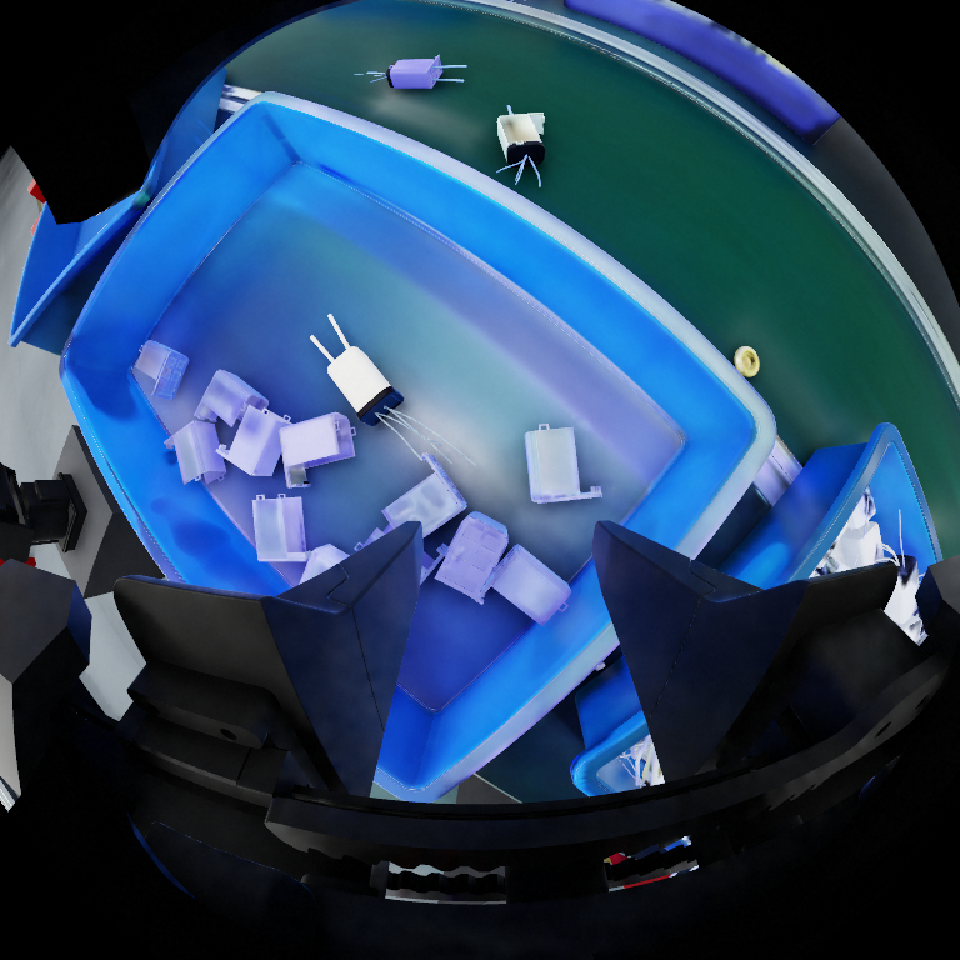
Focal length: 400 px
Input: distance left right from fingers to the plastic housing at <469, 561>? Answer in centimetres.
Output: left: 1.3 cm
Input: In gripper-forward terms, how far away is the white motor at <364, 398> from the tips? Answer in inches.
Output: approx. 4.9 in
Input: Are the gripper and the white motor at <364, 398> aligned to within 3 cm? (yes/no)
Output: no
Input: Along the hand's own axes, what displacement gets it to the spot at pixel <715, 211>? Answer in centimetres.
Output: right: 19.0 cm, up: 18.0 cm, forward: 20.3 cm
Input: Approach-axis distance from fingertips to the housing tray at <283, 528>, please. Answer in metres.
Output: approx. 0.099 m
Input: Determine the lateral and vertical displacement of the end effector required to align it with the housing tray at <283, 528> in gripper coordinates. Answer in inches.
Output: left: 5.0 in, down: 2.0 in
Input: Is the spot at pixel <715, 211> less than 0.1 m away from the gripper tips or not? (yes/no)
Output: no
